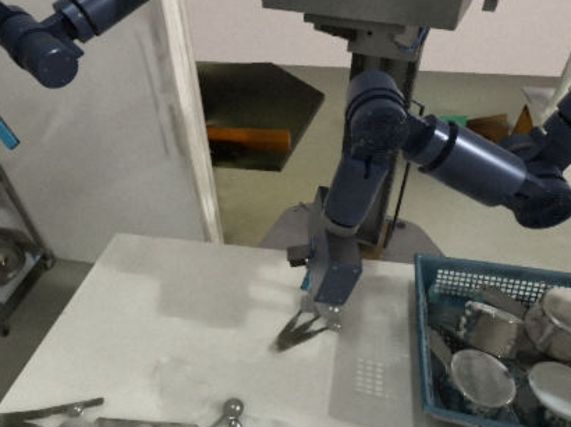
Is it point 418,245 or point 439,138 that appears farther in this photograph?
point 418,245

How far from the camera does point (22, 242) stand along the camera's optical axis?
159.5 cm

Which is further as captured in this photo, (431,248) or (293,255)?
(431,248)

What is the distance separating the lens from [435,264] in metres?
0.629

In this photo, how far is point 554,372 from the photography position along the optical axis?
0.508 m

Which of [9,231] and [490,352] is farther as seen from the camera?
[9,231]

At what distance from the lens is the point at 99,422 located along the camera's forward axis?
0.497 metres

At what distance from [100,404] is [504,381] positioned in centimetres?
52.1

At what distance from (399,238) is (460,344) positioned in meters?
0.666

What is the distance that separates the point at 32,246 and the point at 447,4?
168.6 cm

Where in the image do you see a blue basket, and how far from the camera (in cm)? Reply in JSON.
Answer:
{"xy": [426, 270], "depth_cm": 63.4}

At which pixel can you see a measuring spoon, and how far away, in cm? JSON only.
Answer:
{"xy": [323, 309], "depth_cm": 62.5}

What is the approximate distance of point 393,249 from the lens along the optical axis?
120.7cm

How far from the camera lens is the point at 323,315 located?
62.5 centimetres

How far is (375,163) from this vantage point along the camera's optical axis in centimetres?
46.4

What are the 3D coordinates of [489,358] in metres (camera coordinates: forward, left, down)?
(0.522, -0.265, 0.188)

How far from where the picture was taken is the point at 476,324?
0.538 m

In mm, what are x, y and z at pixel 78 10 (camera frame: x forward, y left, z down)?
(654, 348, -342)

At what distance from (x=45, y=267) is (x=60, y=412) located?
133.9cm
